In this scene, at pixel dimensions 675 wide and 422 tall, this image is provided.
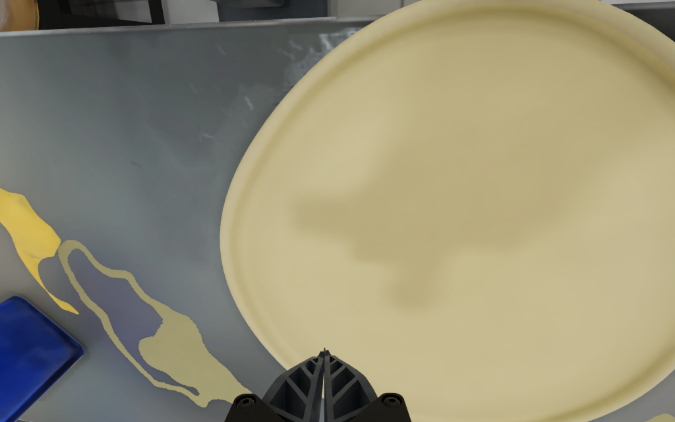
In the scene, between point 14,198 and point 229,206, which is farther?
point 14,198

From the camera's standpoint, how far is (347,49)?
0.619 ft

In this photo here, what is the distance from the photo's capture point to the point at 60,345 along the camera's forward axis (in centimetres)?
34.0

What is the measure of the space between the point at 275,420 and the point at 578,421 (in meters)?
0.292

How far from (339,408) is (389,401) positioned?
2.1 centimetres

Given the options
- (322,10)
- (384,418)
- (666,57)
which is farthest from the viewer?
(322,10)

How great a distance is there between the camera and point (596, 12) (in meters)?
0.162

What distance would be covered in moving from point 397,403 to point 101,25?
3.388 ft

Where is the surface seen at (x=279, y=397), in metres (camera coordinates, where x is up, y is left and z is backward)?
(-0.066, 0.021, -0.120)

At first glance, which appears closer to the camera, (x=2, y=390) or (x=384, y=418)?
(x=384, y=418)

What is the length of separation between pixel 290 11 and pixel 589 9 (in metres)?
0.781

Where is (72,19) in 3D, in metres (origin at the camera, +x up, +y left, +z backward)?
(0.416, 0.575, -0.740)

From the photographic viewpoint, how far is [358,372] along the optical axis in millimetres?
130

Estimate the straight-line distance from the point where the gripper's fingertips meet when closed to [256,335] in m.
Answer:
0.151

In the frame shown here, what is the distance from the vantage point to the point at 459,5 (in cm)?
17.2

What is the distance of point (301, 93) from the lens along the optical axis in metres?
0.204

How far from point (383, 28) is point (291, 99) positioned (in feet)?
0.213

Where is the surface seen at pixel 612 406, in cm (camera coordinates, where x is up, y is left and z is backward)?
(-14.8, -20.8, -25.8)

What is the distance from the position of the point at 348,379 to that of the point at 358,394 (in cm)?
1.1

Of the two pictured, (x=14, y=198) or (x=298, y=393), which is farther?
(x=14, y=198)

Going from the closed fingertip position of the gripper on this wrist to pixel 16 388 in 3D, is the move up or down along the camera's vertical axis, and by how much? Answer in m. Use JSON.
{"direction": "down", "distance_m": 0.093}

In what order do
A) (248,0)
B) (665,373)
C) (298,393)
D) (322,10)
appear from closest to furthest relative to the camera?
1. (298,393)
2. (665,373)
3. (248,0)
4. (322,10)

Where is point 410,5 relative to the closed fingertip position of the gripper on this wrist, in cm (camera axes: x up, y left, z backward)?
(17.0, -4.4, -1.2)

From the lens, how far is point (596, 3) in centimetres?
16.2

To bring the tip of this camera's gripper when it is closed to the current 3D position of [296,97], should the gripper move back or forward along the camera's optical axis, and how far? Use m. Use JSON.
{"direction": "forward", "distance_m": 0.039}

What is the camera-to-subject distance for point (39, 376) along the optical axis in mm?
315

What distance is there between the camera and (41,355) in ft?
1.066
